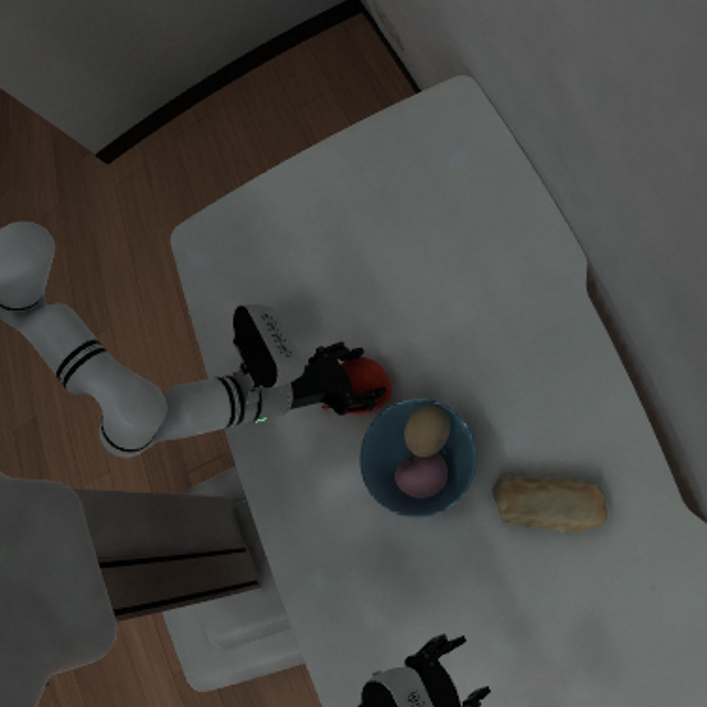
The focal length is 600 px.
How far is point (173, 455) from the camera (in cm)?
181.4
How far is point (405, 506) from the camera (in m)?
0.776
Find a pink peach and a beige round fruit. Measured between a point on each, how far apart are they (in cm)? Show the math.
Pink peach: at (429, 484), depth: about 75.3 cm
Beige round fruit: at (429, 429), depth: about 73.3 cm
Difference in the image plane: about 6.8 cm
Depth difference = 75.3 - 73.3 = 2.0 cm
Straight-line distance = sqrt(difference in the image plane^2 + depth difference^2) = sqrt(6.8^2 + 2.0^2) = 7.1 cm
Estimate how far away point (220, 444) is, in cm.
176.5
